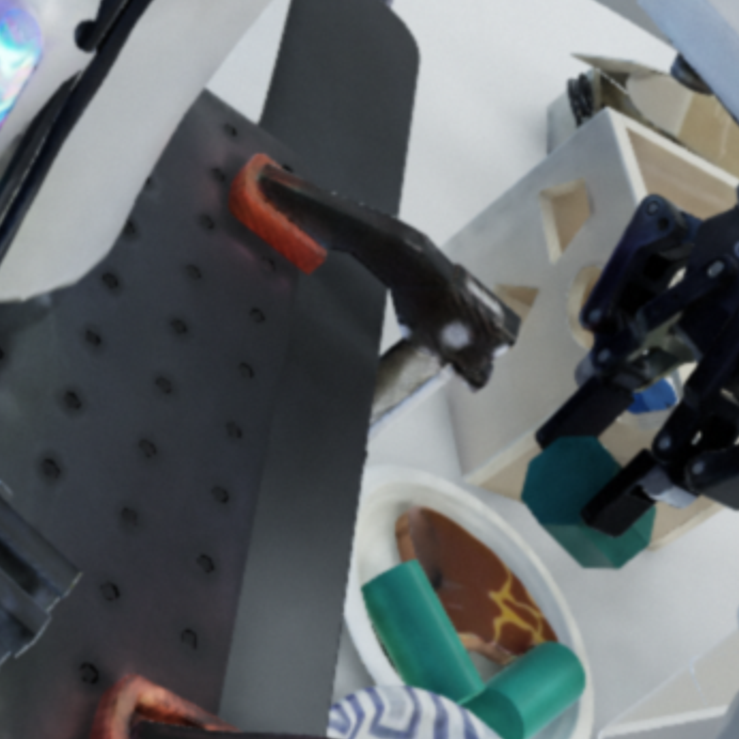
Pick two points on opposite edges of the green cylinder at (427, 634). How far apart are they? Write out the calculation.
Physical size ≈ 2.9 cm
Opposite edges: (388, 656), (450, 623)
Apparent size = √((450 - 388)² + (656 - 623)²) = 70 px
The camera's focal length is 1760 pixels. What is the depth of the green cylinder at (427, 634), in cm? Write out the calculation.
Depth = focal length · physical size / apparent size = 1760 · 2.9 / 70 = 72.9 cm
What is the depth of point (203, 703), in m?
0.45
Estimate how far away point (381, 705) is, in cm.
66.5
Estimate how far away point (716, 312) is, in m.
0.65
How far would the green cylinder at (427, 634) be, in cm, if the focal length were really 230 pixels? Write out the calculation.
Depth = focal length · physical size / apparent size = 230 · 2.9 / 70 = 9.5 cm
